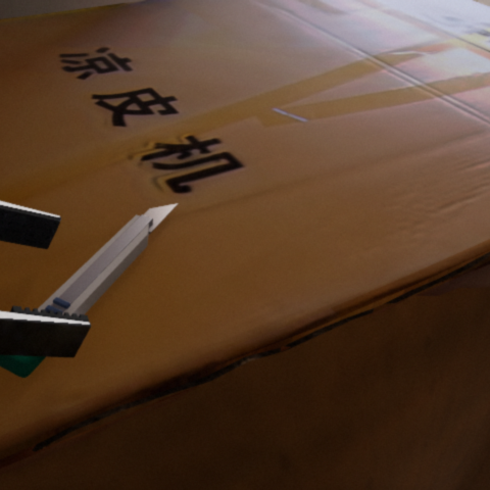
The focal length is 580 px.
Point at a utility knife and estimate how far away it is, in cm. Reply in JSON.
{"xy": [92, 278], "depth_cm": 33.7}
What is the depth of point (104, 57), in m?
0.615
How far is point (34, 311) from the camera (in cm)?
27.3
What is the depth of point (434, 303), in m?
0.377
